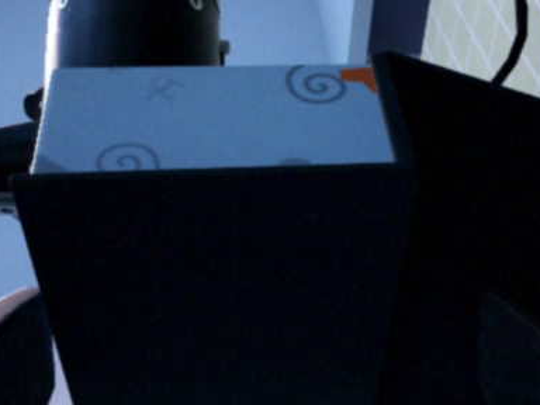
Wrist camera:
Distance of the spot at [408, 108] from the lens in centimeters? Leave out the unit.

16.1

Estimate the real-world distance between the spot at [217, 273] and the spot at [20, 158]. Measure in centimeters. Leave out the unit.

11.0

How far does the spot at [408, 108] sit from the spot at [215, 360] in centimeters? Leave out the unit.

6.5

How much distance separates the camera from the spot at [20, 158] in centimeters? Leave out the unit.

23.2

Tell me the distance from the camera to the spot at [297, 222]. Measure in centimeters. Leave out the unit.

13.8

